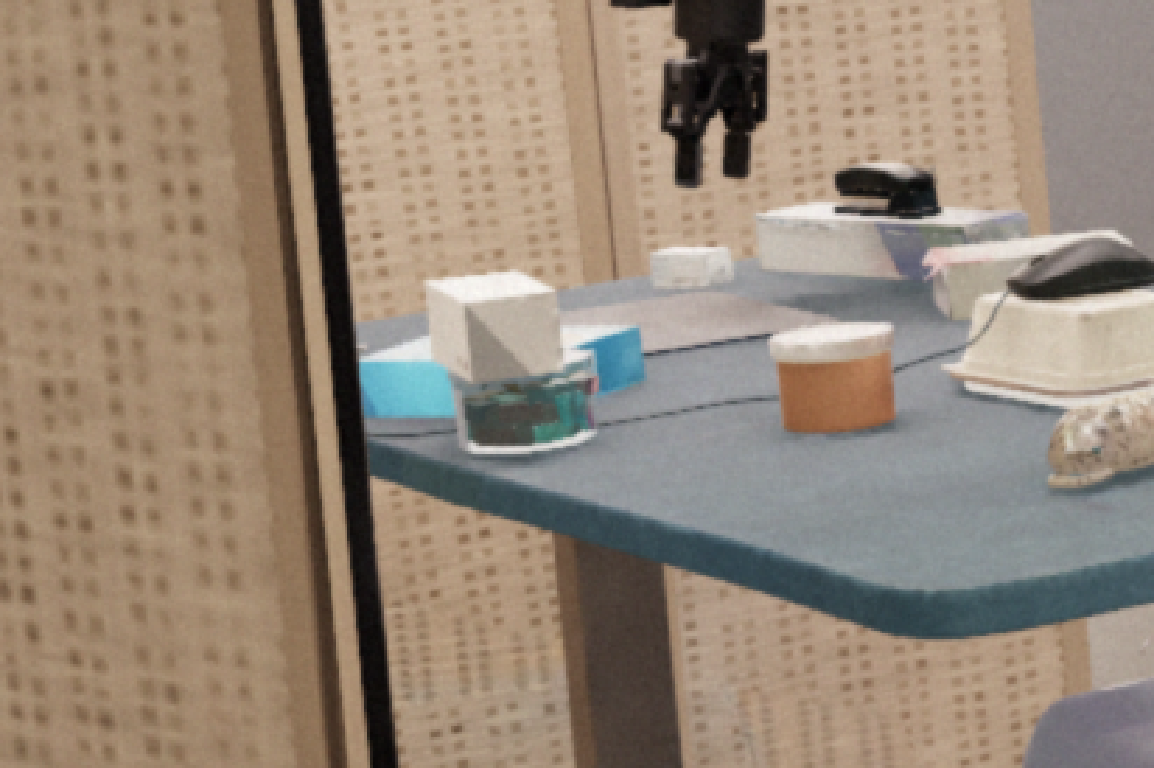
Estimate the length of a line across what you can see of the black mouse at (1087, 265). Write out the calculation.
Real size ≈ 10.0 cm
Endpoints: (1006, 278), (1148, 257)
Size in the image = √((1148 - 1006)² + (278 - 257)²) = 144 px
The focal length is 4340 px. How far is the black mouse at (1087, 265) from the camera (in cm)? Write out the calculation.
Distance from the camera = focal length × real size / size in the image = 4340 × 10.0 / 144 = 301.4 cm
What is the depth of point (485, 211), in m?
4.14
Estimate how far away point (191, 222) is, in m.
2.08
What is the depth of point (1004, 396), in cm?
301.8
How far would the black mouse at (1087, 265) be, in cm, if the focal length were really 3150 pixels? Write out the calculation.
Distance from the camera = focal length × real size / size in the image = 3150 × 10.0 / 144 = 218.8 cm
